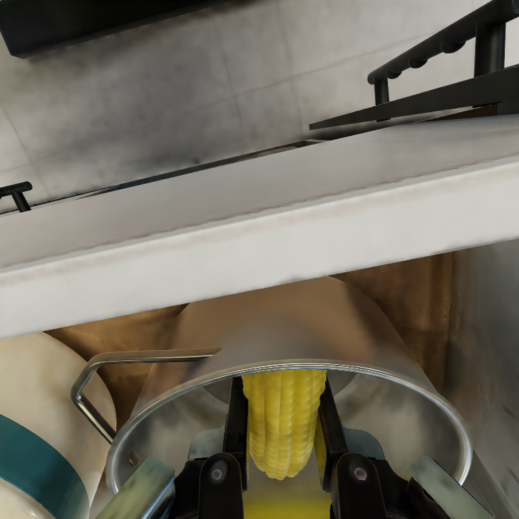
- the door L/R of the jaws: Right
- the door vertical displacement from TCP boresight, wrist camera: Up: 11.6 cm
